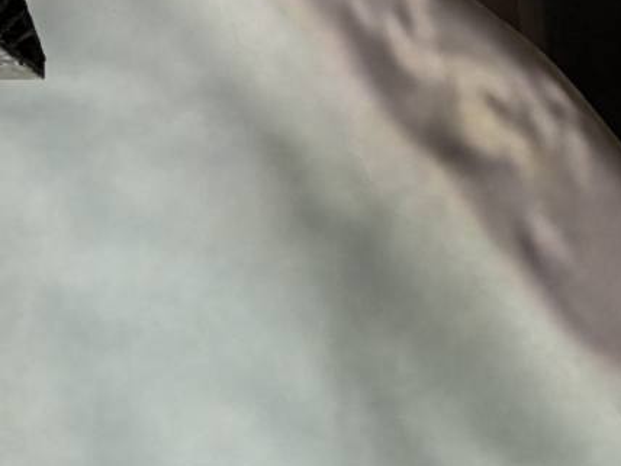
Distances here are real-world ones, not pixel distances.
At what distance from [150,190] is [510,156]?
108mm

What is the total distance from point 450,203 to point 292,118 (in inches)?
2.14

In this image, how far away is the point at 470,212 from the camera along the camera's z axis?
27.4 centimetres

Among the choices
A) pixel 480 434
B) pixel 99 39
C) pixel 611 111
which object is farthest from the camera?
pixel 611 111

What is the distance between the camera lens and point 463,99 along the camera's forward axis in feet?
0.920

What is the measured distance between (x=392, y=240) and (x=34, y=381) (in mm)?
114

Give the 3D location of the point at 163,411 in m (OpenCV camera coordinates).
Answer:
(-0.043, 0.052, 0.272)

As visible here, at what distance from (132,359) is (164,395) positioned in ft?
0.047

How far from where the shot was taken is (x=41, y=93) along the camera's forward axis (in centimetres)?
28.8

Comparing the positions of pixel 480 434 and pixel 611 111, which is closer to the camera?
pixel 480 434

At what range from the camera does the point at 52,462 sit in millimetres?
272

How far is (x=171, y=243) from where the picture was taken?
27.8 cm

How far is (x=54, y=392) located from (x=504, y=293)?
13.5 cm

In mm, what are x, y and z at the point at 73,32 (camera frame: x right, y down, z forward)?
(-73, -61, 290)

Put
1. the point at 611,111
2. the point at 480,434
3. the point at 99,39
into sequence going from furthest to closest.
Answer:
the point at 611,111, the point at 99,39, the point at 480,434

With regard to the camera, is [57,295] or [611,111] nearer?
[57,295]

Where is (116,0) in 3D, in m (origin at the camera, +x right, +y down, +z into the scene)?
(-0.059, -0.071, 0.291)

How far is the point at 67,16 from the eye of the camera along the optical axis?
0.291 meters

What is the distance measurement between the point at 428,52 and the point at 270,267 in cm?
8.1

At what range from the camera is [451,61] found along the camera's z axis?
28.1 centimetres

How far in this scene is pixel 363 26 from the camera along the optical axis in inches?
11.20

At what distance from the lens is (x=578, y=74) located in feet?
3.025
